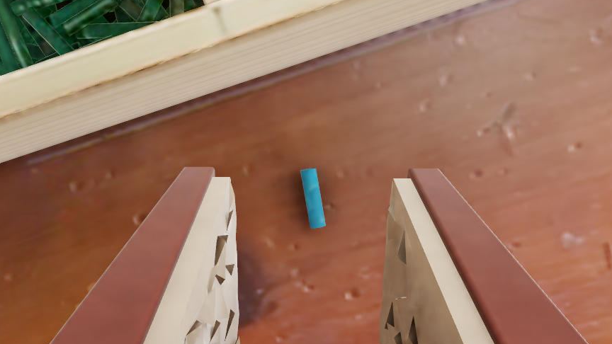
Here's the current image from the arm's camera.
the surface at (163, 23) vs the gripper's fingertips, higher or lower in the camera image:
Higher.
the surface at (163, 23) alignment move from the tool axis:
20 mm to the left and 26 mm up.
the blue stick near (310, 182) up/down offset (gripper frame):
15 mm down.
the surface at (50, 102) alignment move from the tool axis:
37 mm to the left and 15 mm up.
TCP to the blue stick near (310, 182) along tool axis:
72 mm.
